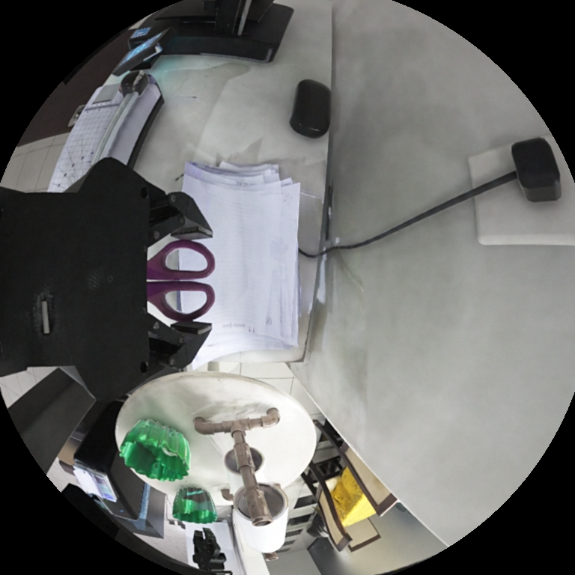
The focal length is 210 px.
**How far into the scene is the purple scissors @ (160, 293), counting from the camera?
A. 38.8 cm
B. 23.6 cm
C. 14.3 cm**
C

**How far into the scene is the green fluted container @ (141, 455), counting from the camera?
A. 14.5 cm
B. 3.1 cm
C. 6.7 cm
D. 31.4 cm**
D

**How far into the scene is the brown pipe stand @ (201, 424), counting from the camera?
A. 24.3 cm
B. 38.1 cm**
B

**How far into the scene is the black power cord @ (499, 183), counting from the camera?
A. 10.2 cm
B. 7.1 cm**
B

**How far into the scene is the surface at (507, 231), counting from the camera?
A. 8.2 cm
B. 16.4 cm**
A

**How far into the scene is the surface at (242, 327), counting from the camera?
A. 29.1 cm
B. 54.0 cm**
A

**Camera-to-surface at (314, 102) range?
A. 8.5 cm
B. 15.3 cm
C. 4.7 cm
D. 27.6 cm**
D

**Okay, the surface at (141, 221) versus the surface at (105, 431): which one's closer to the camera?
A. the surface at (105, 431)
B. the surface at (141, 221)**
B

